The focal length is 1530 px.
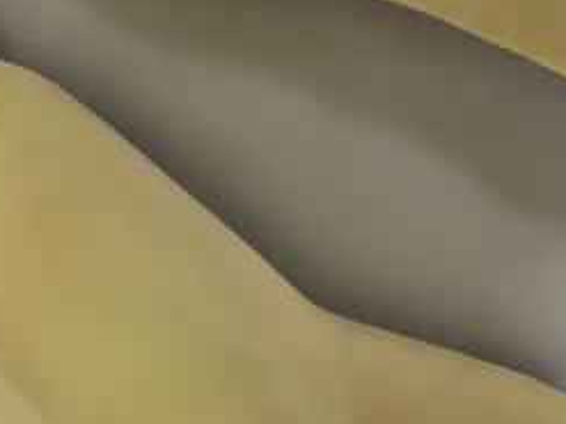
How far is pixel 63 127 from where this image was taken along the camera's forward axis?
108 millimetres

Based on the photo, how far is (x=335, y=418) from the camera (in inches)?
4.18

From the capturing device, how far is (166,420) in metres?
0.088

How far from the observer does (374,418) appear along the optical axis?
0.364ft

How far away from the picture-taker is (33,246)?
3.65 inches

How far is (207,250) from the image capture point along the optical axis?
11.0 cm
